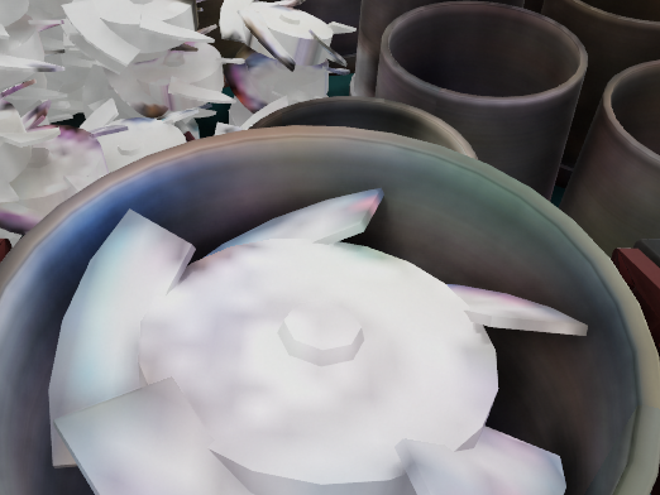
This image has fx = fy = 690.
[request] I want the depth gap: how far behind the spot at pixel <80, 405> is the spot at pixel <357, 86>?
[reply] 21.5cm
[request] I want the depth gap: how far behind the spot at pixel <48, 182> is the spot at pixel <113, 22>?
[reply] 3.6cm
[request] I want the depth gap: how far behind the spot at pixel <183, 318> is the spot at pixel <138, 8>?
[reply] 15.1cm
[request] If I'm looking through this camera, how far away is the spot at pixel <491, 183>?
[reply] 7.2cm
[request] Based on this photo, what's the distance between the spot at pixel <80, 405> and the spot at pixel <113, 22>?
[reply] 17.2cm
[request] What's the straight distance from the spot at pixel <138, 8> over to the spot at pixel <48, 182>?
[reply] 7.1cm
